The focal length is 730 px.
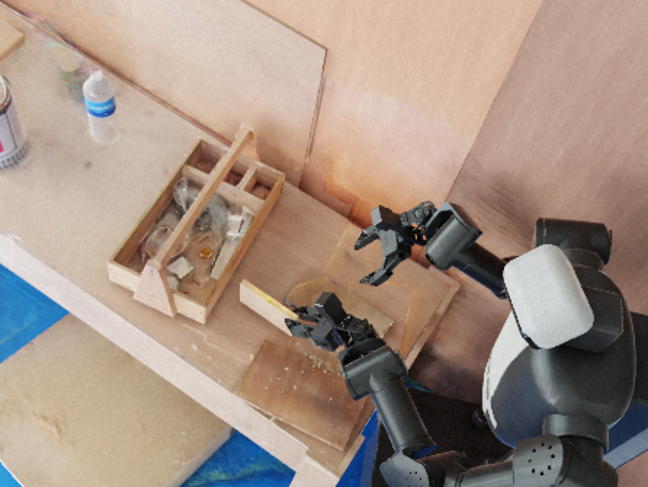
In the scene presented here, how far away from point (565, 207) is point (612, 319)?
1.729 ft

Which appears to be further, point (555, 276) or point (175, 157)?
point (175, 157)

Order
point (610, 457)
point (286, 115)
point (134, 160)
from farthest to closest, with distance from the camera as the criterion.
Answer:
point (134, 160) → point (286, 115) → point (610, 457)

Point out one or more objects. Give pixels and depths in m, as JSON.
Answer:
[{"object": "water bottle", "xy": [103, 111], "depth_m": 2.008}, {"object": "wooden offcut", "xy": [276, 311], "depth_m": 1.811}, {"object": "wooden tool caddy", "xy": [151, 285], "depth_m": 1.778}]

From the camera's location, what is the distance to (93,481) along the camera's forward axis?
7.002ft

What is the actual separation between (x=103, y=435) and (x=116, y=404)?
0.10 m

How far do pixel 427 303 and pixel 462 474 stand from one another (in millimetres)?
694

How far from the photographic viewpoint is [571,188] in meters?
1.60

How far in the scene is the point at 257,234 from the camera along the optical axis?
204.0 centimetres

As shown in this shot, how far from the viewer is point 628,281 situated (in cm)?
170.5

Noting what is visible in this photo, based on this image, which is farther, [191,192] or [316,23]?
[191,192]

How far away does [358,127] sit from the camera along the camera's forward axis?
1854 mm

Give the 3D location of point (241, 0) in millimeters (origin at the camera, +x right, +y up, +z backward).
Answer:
(-198, 587, -1764)

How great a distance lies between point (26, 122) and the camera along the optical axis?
2.13 m

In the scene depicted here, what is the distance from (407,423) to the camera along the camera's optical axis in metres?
1.47

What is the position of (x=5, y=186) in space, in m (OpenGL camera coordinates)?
(-0.860, 0.154, -2.005)

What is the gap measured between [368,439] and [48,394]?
1031 mm

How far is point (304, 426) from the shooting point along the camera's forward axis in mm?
1759
